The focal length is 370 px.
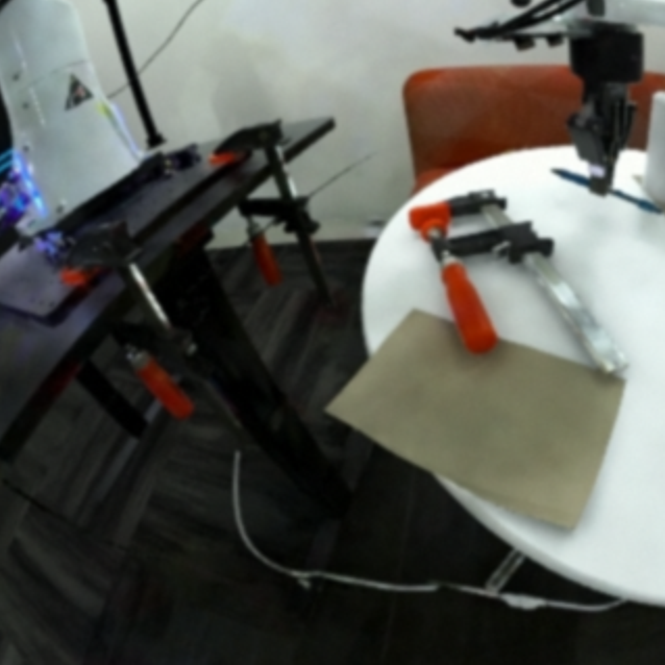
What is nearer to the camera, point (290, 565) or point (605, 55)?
point (605, 55)

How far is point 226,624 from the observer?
2.344ft

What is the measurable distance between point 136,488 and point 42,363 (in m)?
1.094

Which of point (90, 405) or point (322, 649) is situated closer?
point (322, 649)

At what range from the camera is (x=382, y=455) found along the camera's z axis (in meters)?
0.972

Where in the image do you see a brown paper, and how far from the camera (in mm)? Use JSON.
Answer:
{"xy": [488, 417], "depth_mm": 201}

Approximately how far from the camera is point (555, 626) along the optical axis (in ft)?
1.730

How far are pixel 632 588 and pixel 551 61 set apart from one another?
1.535m

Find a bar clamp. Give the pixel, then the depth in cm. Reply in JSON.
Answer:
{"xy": [470, 303], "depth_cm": 24.0}

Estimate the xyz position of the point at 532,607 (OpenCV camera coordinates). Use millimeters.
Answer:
(391, 603, 566)

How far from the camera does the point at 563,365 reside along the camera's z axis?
0.676 feet

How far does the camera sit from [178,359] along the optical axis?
0.270 m

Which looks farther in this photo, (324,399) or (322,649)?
(324,399)

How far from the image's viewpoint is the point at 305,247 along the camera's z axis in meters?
0.434

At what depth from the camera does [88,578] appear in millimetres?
834

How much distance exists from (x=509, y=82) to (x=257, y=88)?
105.4 cm

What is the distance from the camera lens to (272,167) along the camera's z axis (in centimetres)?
36.4

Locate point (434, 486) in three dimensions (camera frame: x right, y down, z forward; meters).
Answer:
(0.246, 0.394, 0.867)

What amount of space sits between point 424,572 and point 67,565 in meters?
1.122
